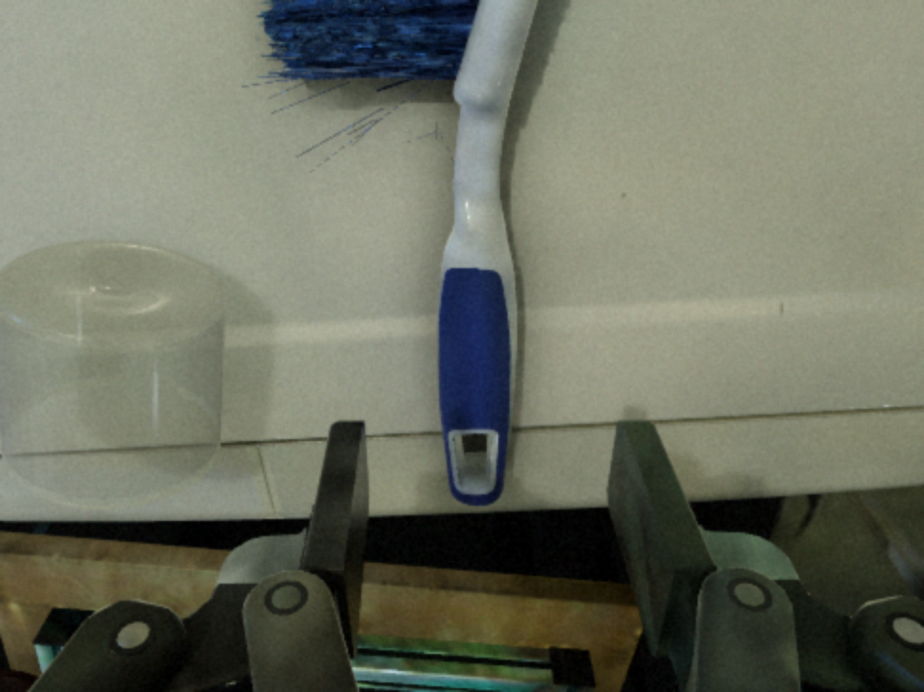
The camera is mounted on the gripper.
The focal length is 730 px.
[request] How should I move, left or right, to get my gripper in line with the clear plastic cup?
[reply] Left.
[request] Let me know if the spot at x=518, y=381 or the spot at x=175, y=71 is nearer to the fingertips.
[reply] The spot at x=518, y=381.
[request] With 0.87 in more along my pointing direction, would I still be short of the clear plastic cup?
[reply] Yes.
